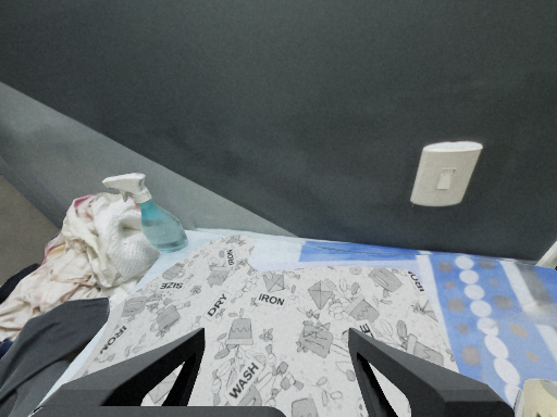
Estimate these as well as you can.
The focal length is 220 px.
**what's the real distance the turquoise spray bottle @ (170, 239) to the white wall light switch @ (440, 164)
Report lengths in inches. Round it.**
About 23 in.

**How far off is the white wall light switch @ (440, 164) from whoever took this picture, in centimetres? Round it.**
About 36 cm.

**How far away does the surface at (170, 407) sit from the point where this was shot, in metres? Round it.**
About 0.06 m.

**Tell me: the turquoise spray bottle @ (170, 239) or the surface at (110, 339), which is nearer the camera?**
The surface at (110, 339).

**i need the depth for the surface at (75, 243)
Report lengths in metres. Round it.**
About 0.64 m.

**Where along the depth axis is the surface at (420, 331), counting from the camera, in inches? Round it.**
About 14 in.

